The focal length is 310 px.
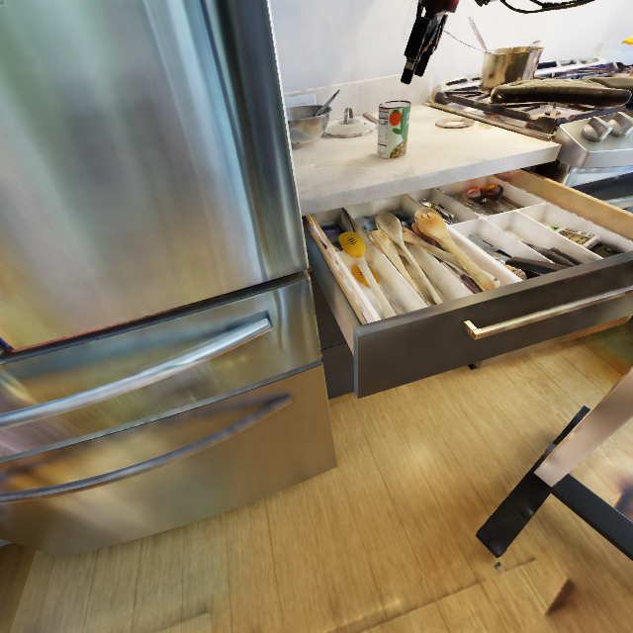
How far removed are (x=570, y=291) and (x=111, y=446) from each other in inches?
35.27

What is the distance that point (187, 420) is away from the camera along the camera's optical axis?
654 millimetres

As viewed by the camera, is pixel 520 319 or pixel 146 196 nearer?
pixel 146 196

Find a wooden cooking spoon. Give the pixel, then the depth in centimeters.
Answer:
(395, 233), 70.3 centimeters

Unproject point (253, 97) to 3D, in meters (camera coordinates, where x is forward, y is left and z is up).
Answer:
(0.347, 0.071, 0.246)

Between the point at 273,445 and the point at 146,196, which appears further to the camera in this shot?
the point at 273,445

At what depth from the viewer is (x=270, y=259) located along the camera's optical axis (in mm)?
480

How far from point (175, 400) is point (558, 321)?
0.722 metres

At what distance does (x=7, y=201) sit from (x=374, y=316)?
1.625 feet

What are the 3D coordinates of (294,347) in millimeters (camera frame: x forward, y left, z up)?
(621, 45, -63)

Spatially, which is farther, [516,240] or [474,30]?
[474,30]

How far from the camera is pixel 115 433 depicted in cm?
61.6

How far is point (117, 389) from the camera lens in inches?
18.46

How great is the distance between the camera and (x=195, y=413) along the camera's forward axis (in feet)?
2.124

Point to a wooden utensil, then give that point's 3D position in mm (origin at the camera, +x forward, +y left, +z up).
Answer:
(433,221), at (691, -263, 214)

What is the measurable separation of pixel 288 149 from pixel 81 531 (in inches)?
43.95

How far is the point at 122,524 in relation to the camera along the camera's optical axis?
34.61 inches

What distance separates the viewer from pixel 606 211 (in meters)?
0.654

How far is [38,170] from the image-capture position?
0.325 m
